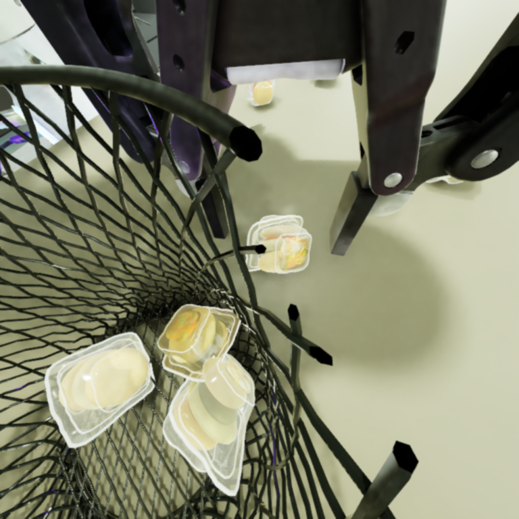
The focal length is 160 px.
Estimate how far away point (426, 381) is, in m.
0.087
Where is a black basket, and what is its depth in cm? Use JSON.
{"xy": [202, 115], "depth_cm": 1.6}
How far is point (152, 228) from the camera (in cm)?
15.0
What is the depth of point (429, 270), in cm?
10.8
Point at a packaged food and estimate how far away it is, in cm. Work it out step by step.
Position in the image: (229, 395)
Edges: (168, 413), (245, 428)
Span in pixels = sqrt((245 - 168)**2 + (428 - 413)**2) = 78 px
Physical span ~ 3.1 cm
Depth = focal length * physical span / span in pixels = 160 * 3.1 / 78 = 6.4 cm
